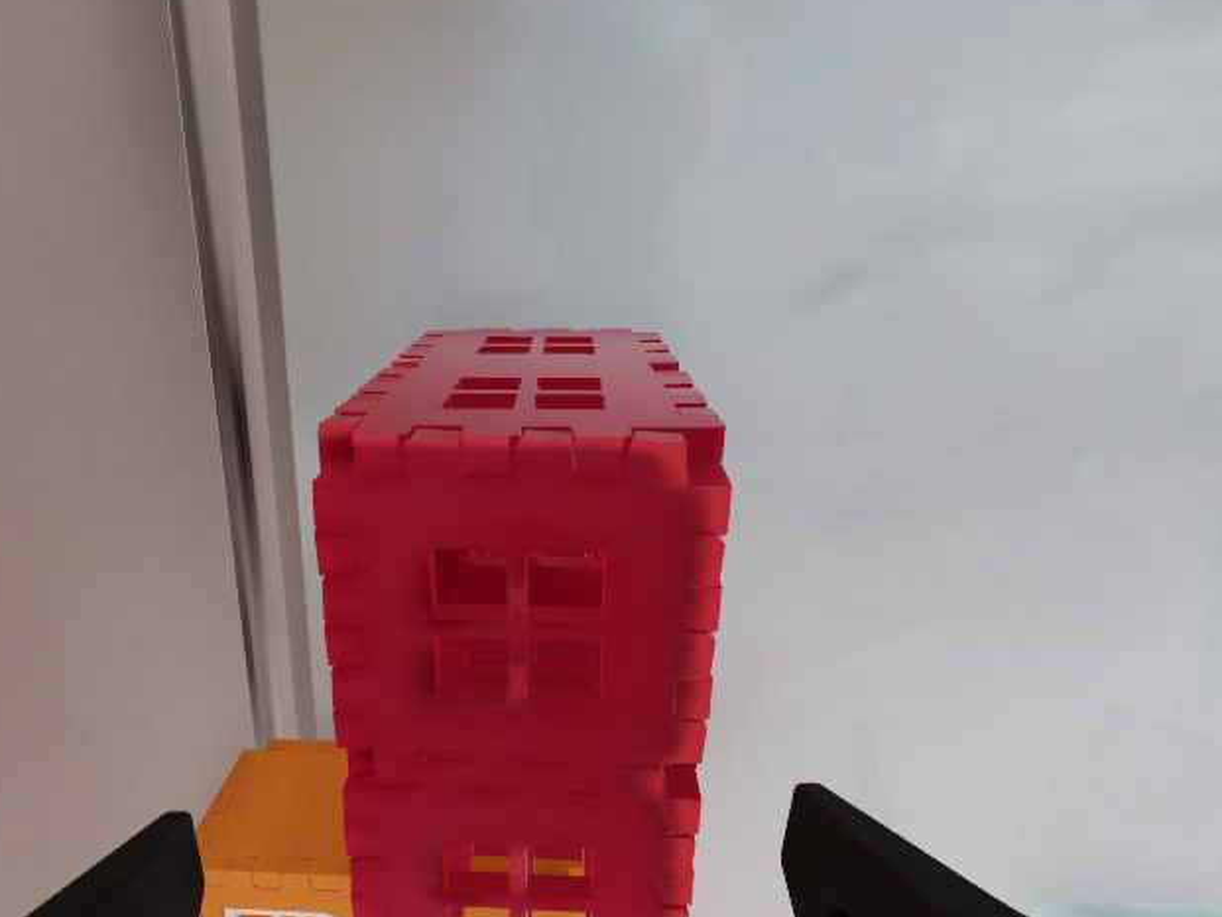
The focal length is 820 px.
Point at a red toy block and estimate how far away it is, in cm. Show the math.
Position in the image: (605, 510)
Edges: (331, 677), (712, 677)
Size in pixels = 712 − 331 = 381 px
Actual size ≈ 5.2 cm
Distance = focal length × actual size ÷ size in pixels = 820 × 5.2 ÷ 381 = 11.2 cm
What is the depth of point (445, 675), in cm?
14.1
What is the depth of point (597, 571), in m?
0.158
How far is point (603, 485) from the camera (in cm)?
10.2
